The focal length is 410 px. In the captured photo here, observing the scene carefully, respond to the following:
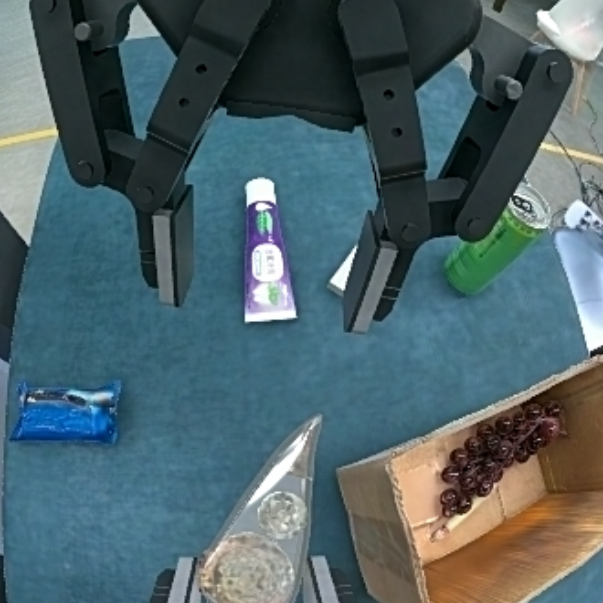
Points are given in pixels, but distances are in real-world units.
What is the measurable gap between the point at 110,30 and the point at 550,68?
0.11 m

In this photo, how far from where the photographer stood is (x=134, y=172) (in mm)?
98

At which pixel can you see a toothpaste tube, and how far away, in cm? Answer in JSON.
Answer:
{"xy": [267, 289], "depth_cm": 41.2}

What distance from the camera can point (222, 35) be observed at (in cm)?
7.0

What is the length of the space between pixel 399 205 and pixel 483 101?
0.04 metres

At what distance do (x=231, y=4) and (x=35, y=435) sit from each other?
0.38 metres

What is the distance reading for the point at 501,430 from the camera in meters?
0.36

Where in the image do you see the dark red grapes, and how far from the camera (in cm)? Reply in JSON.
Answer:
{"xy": [539, 435], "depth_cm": 33.8}

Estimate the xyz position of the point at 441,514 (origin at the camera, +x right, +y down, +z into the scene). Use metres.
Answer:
(0.144, 0.207, 0.351)

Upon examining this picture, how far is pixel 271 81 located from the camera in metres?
0.08

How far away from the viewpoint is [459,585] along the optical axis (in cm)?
24.8

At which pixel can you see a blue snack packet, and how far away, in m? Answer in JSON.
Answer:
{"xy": [74, 417], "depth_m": 0.311}

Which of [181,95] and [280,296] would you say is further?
[280,296]

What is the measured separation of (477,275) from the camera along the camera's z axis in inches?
16.43

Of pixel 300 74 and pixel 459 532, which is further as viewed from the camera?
pixel 459 532

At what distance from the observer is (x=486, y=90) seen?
0.289 ft

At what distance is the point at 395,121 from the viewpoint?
0.276 ft

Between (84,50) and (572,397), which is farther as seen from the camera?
(572,397)

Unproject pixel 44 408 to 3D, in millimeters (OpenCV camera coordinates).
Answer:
(-231, 100, 311)

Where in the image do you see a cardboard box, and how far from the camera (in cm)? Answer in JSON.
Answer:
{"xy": [565, 488], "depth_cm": 34.1}

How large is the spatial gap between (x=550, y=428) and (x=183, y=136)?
15.71 inches
